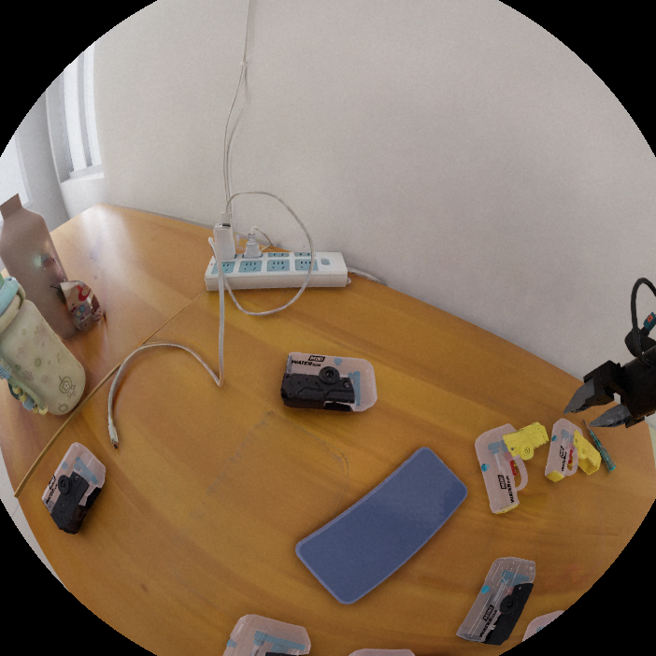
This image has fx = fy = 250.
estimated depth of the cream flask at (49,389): 150 mm
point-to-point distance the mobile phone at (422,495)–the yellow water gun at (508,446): 112 mm
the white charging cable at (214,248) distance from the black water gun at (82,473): 266 mm
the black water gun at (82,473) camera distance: 133 mm
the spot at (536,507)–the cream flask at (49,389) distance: 562 mm
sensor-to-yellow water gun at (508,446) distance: 204 mm
